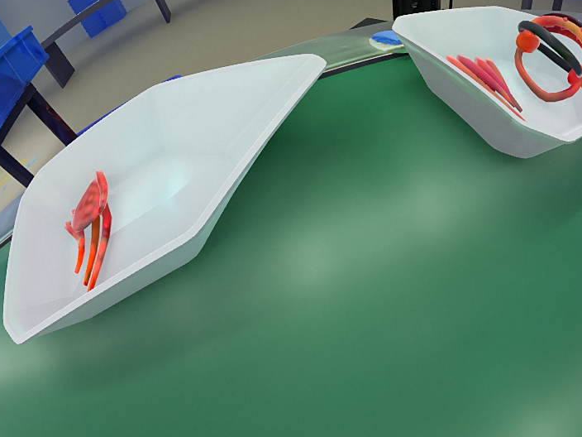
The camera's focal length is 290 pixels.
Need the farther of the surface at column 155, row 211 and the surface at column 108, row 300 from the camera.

the surface at column 155, row 211

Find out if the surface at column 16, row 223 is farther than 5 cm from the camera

yes

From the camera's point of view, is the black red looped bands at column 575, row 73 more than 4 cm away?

yes

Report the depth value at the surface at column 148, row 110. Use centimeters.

~10.5 cm

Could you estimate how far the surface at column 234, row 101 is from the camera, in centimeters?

~9.8 cm

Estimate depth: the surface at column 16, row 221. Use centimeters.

~8.3 cm

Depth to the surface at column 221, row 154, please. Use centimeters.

~10.4 cm

